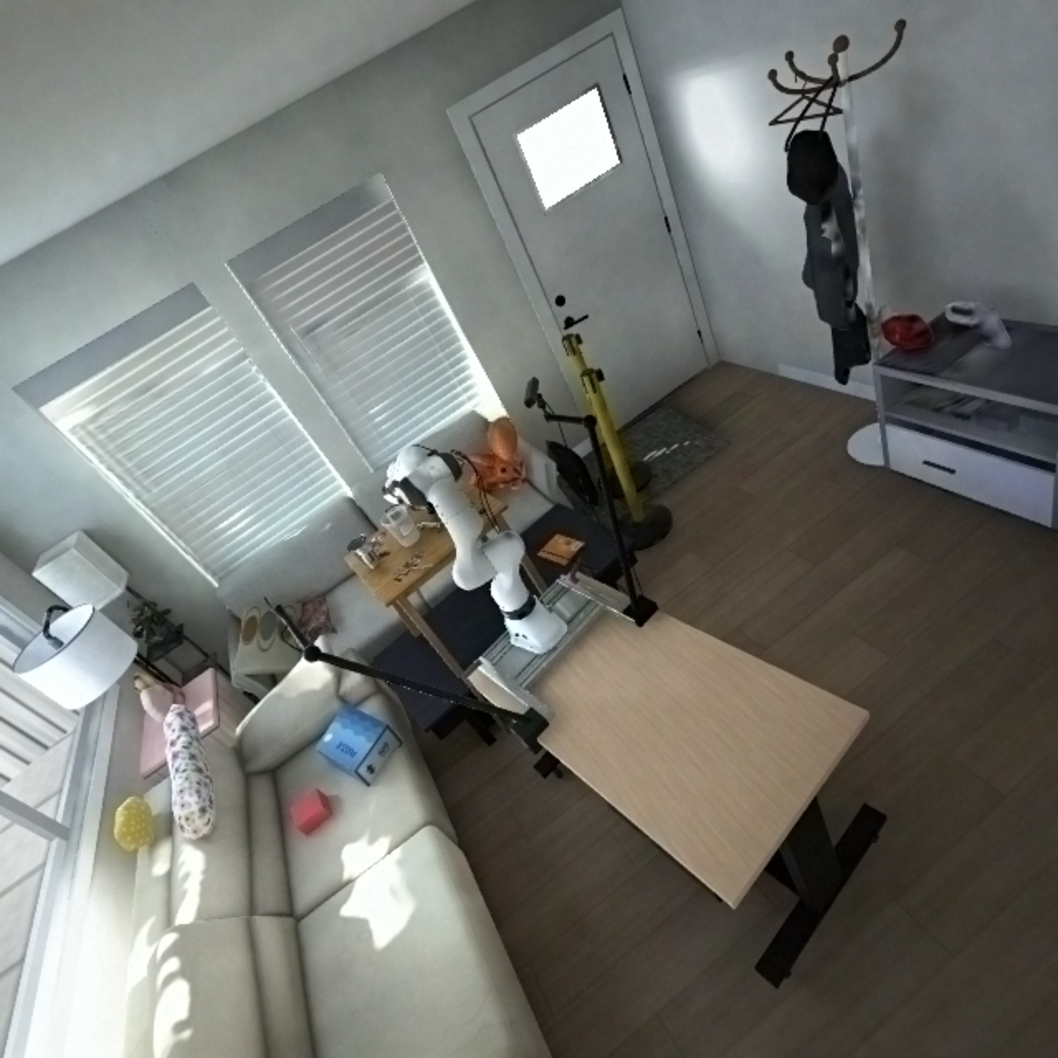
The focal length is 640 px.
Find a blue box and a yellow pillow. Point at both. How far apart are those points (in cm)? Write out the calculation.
Blue box: at (351, 744), depth ~ 258.6 cm
Yellow pillow: at (139, 824), depth ~ 248.4 cm
Gap across the image ~ 83.6 cm
Depth gap = 258.6 - 248.4 = 10.2 cm
Total distance = sqrt(gap across the image**2 + depth gap**2) = sqrt(83.6**2 + 10.2**2) = 84.2 cm
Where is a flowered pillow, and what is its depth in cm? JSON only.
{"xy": [199, 782], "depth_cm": 248.9}
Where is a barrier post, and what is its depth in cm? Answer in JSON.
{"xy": [650, 529], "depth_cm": 343.9}
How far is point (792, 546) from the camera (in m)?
3.01
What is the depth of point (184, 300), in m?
3.03
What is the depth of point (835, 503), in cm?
309.1
